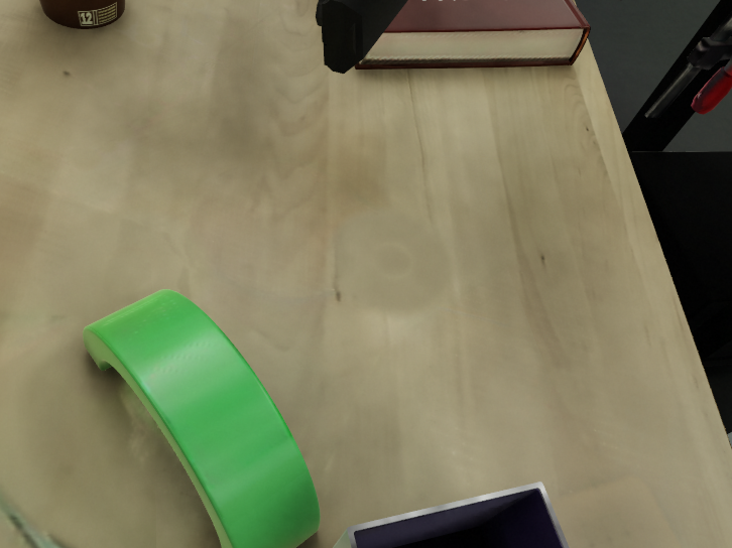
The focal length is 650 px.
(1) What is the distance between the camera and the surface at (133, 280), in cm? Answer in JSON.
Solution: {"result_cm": 36.2}
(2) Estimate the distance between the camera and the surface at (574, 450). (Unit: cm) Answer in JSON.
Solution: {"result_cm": 36.3}
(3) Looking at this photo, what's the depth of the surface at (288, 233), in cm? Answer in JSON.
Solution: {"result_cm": 40.4}
